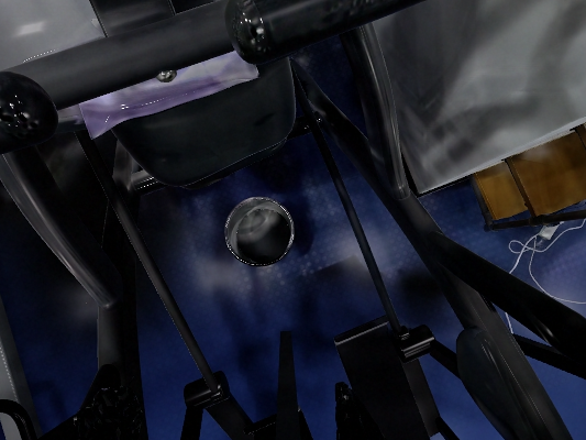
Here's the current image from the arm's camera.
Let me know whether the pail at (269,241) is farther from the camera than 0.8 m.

Yes

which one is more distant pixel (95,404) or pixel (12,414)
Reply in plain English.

pixel (12,414)

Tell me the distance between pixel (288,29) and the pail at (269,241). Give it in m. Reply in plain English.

About 1.2 m.

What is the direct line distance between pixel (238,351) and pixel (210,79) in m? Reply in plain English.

Roughly 1.2 m.

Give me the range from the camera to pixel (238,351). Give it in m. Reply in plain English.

Roughly 1.4 m.

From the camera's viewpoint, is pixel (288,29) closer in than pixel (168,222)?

Yes

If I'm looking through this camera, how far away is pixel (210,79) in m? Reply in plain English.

Maybe 0.4 m.

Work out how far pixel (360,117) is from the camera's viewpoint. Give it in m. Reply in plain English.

Roughly 1.5 m from the viewpoint.

